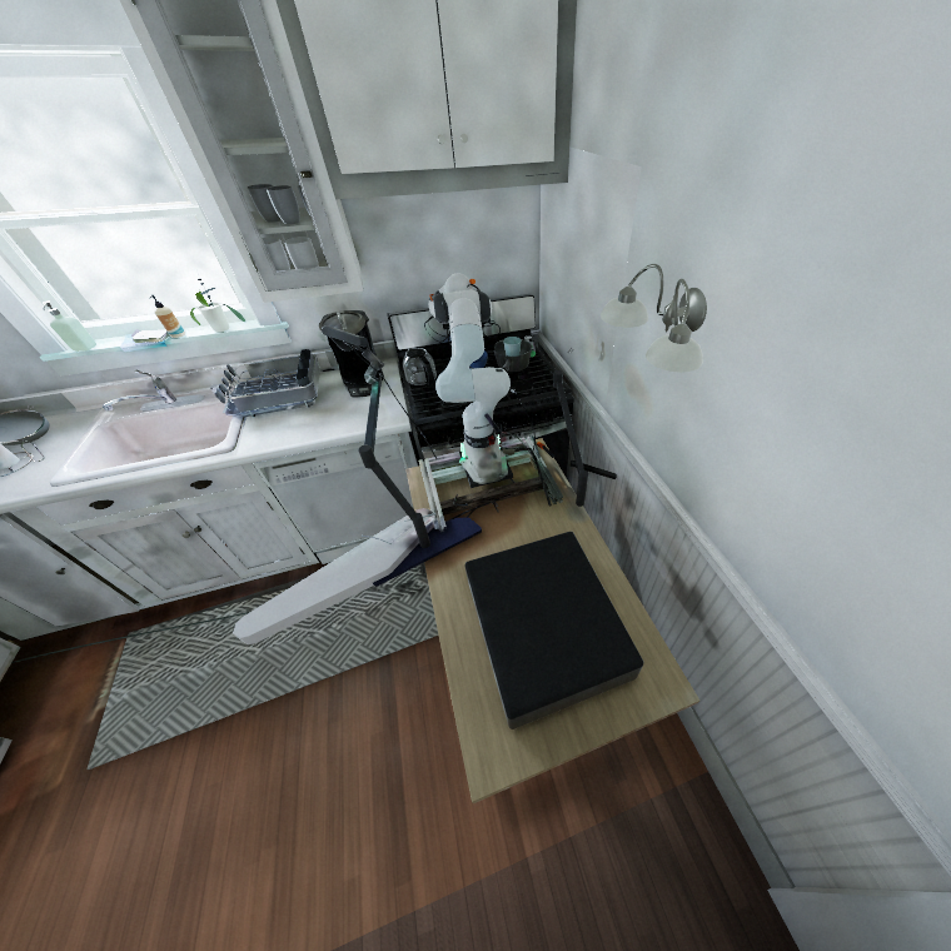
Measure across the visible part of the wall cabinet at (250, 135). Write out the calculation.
Real size: about 30.9 cm
Edge pixels: (206, 156), (295, 115)
Apparent size = sqrt((295 - 206)^2 + (156 - 115)^2) = 98 px
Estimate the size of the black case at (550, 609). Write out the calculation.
Real size: about 45.1 cm
Edge pixels: (531, 543), (578, 703)
Apparent size = sqrt((578 - 531)^2 + (703 - 543)^2) = 167 px
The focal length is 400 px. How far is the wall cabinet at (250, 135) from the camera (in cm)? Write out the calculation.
Depth = focal length * real size / apparent size = 400 * 30.9 / 98 = 126.1 cm
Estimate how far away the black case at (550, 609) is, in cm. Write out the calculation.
Depth = focal length * real size / apparent size = 400 * 45.1 / 167 = 108.0 cm
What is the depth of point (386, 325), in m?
2.077
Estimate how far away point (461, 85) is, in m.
1.332
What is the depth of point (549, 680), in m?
0.957
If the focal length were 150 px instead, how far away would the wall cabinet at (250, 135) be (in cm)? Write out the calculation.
Depth = focal length * real size / apparent size = 150 * 30.9 / 98 = 47.3 cm
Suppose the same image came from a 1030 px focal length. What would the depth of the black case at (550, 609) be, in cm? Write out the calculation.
Depth = focal length * real size / apparent size = 1030 * 45.1 / 167 = 278.2 cm
